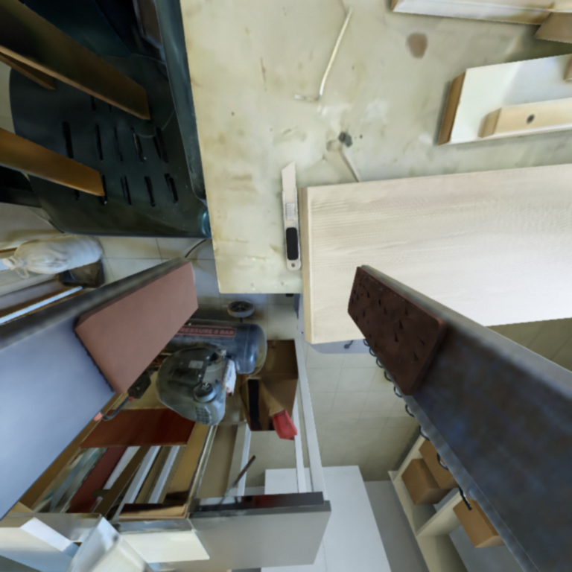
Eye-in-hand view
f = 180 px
> Which has the larger depth value, the wooden stool at (44, 57) or point (93, 532)? Answer in a sentence.
Ranking the wooden stool at (44, 57) and point (93, 532) by depth, the farther comes out as point (93, 532).
> Tell me the distance from the viewpoint to point (482, 113). Answer in a sentence.
The estimated depth of point (482, 113) from the camera is 21.3 cm.
> Give the depth of the utility knife at (291, 205) relative to the camera. Answer in a sentence.
The z-distance from the camera to the utility knife at (291, 205) is 25.1 cm.
> Now find how far the wooden stool at (44, 57) is from the white board at (477, 108). Answer in a sentence.
In the real scene, the white board at (477, 108) and the wooden stool at (44, 57) are separated by 53.1 cm, point to point.
> Estimate the distance between the camera and the white board at (477, 108). Answer in a sentence.
The distance from the camera to the white board at (477, 108) is 21.0 cm.
> Point (506, 164) — depth? Answer in a sentence.
The estimated depth of point (506, 164) from the camera is 25.3 cm.
> So how far away from us is point (17, 276) in this picture? Answer in a sentence.
Along the camera's viewing axis, point (17, 276) is 85.4 cm out.
> What distance is point (184, 196) from the camera at? Answer in a sentence.
The distance from the camera to point (184, 196) is 42.8 cm.
